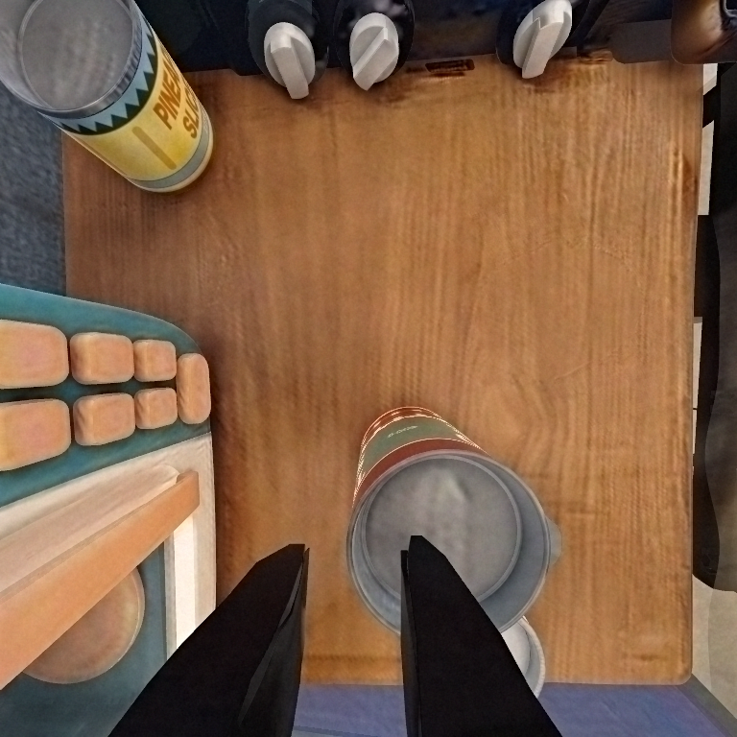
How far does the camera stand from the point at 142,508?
0.328 ft

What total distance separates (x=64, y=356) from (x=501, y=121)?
0.803 ft

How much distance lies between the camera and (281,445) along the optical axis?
169 millimetres

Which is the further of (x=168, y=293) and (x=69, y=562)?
(x=168, y=293)

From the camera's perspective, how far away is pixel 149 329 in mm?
118

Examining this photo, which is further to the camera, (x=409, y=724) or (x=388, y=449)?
(x=388, y=449)

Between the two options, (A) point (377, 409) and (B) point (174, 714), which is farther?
(A) point (377, 409)

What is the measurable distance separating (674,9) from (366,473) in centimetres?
29.2

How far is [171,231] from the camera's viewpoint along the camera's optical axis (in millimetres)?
168

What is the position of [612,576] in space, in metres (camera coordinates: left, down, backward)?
(-0.155, 0.132, -0.168)

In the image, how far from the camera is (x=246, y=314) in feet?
0.551

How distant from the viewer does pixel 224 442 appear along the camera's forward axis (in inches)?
6.67

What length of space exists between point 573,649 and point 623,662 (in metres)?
0.033

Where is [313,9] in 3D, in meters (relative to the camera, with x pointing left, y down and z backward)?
(0.028, -0.182, -0.133)

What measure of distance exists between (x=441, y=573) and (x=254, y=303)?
16.5cm

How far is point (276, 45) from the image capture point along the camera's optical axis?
0.135 meters

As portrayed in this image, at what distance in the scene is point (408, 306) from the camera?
0.166 meters
